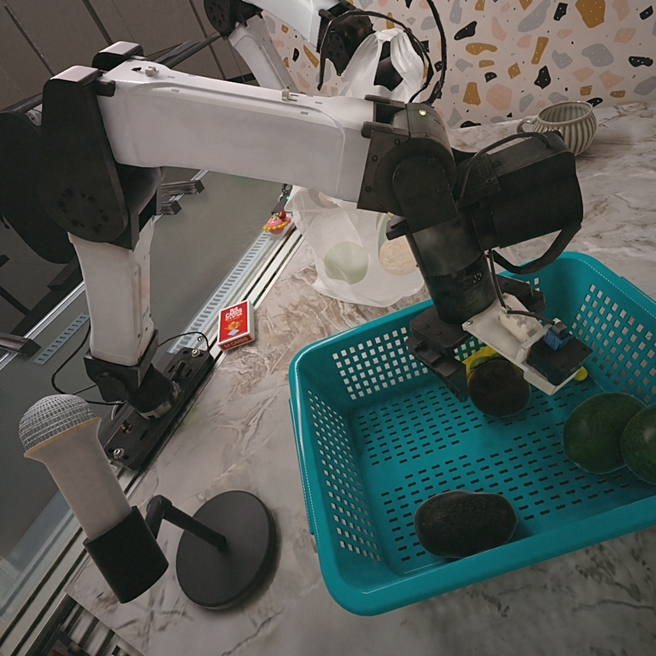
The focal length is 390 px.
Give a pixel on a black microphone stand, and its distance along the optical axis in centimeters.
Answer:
(216, 571), 40.1 centimeters

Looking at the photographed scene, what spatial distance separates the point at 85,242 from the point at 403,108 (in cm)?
28.4

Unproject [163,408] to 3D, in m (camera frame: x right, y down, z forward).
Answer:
(-0.240, 0.118, 0.565)

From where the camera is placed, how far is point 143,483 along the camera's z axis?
527 mm

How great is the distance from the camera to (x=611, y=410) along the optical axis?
13.49 inches

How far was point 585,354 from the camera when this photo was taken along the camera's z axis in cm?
28.5

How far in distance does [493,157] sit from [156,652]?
548 mm

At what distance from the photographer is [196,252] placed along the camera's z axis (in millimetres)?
931

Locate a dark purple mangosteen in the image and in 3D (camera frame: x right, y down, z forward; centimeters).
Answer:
(506, 382), at (18.3, 5.6, 39.9)

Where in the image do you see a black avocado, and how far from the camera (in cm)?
[463,525], 32.6 cm

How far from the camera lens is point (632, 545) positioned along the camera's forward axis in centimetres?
33.0

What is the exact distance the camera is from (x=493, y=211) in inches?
11.60

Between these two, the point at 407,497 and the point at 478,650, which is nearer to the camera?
the point at 478,650

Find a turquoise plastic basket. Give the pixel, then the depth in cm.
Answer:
(380, 591), 27.1 cm

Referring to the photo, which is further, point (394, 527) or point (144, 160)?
point (394, 527)

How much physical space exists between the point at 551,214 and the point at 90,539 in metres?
0.40

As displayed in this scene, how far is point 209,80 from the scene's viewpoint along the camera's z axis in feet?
0.88

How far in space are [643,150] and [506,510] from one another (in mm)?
696

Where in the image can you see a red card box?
[235,319]

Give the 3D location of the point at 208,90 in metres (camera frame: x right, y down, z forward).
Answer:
(-0.080, -0.159, 0.259)

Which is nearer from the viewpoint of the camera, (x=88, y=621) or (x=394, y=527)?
(x=394, y=527)

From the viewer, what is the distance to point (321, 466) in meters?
0.36
